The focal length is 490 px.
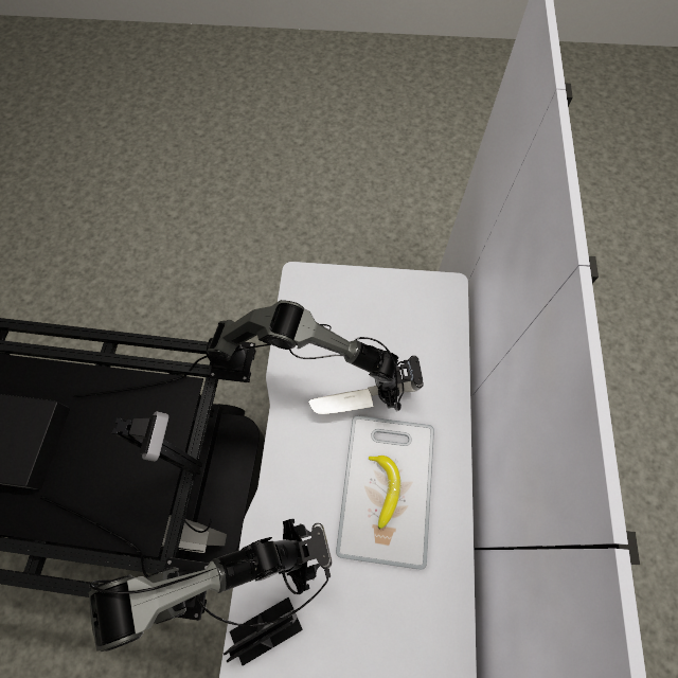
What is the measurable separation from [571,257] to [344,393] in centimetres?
69.8

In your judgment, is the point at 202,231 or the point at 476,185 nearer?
the point at 476,185

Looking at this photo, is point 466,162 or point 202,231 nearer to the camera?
point 202,231

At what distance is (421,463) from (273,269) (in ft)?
4.690

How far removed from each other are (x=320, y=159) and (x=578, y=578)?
2.467 meters

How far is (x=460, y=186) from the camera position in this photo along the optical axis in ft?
8.671

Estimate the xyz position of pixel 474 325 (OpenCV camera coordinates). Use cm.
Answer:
(42.4, -4.2, 153.2)

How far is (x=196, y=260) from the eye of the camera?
2.475 m

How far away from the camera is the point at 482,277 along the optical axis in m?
1.469

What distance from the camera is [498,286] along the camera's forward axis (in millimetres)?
1286

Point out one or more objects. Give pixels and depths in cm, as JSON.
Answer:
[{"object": "knife", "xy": [344, 397], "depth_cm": 134.2}, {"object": "white cutting board", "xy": [358, 515], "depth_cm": 126.8}, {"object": "yellow banana", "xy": [391, 496], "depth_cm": 124.9}]

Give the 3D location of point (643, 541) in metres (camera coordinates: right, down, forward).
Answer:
(1.203, 0.802, 1.929)

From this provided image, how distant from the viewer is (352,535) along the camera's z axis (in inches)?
49.17

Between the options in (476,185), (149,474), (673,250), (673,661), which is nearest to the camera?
(149,474)

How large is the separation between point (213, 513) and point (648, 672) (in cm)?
167.5

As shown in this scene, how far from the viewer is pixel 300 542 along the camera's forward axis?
993 millimetres

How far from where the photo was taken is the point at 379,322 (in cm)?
150.0

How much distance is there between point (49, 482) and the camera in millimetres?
1328
